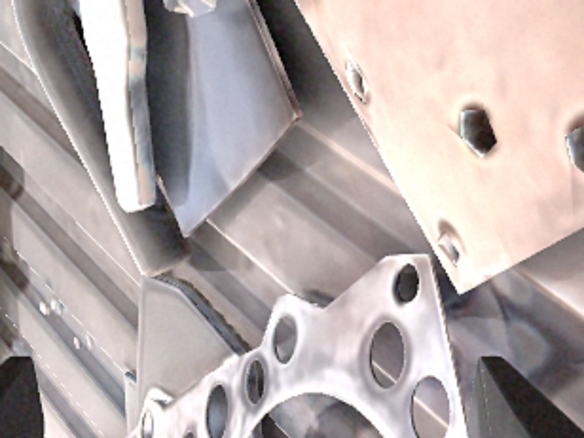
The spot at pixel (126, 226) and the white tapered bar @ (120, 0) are 112 millimeters apart.
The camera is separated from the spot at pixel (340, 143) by 336 millimeters.
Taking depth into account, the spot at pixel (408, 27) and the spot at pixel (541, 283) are 95 millimeters apart.
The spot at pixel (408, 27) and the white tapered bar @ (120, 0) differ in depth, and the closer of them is the spot at pixel (408, 27).
